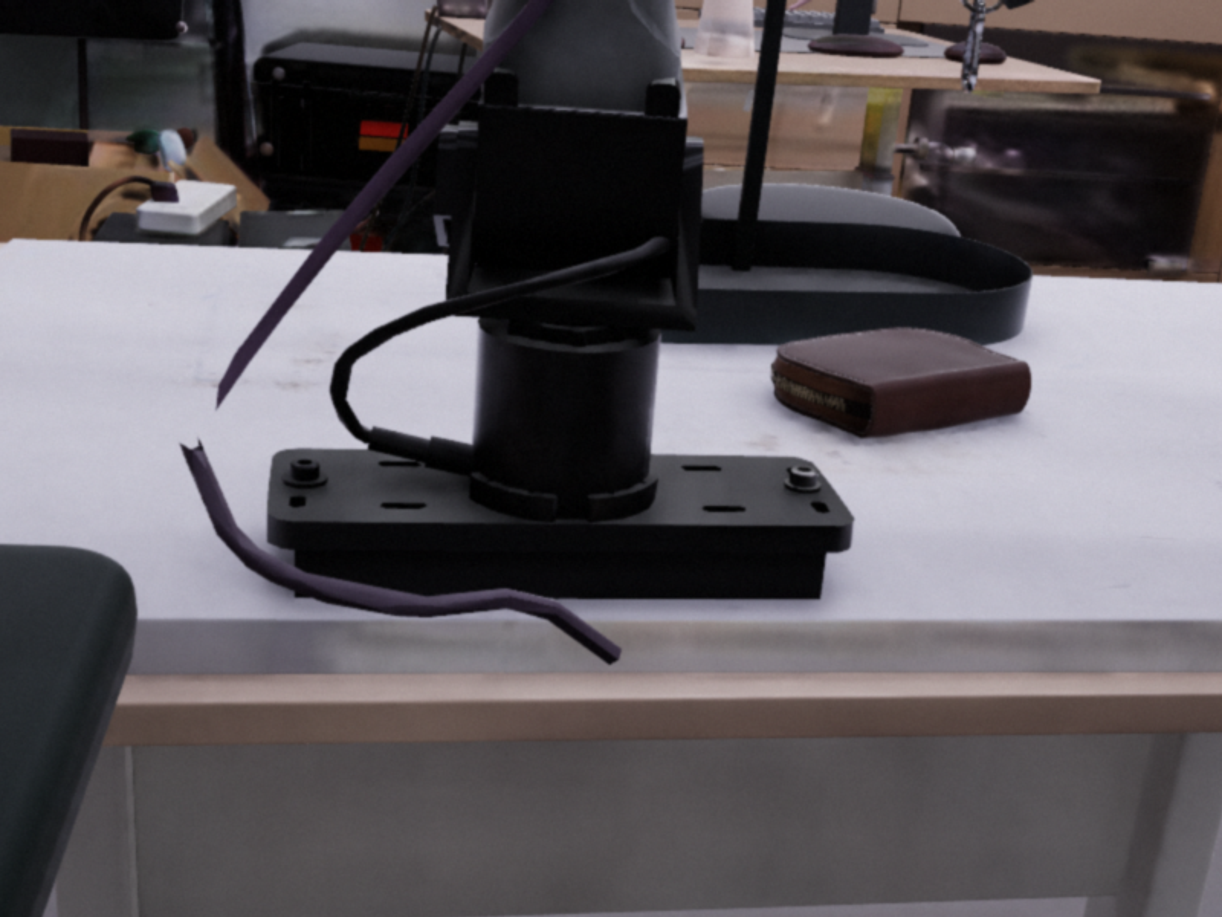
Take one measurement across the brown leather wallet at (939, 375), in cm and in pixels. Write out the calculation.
Physical span: about 12.0 cm
Edges: (774, 396), (1029, 365)
Span in the image = sqrt((1029 - 774)^2 + (396 - 365)^2) = 257 px
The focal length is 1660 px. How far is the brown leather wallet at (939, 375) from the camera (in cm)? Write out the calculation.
Distance = focal length * physical span / span in the image = 1660 * 12.0 / 257 = 77.5 cm
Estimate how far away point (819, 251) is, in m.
1.020
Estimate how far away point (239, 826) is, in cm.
103.7
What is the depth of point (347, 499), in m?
0.558
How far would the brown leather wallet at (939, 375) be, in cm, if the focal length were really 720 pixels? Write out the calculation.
Distance = focal length * physical span / span in the image = 720 * 12.0 / 257 = 33.6 cm
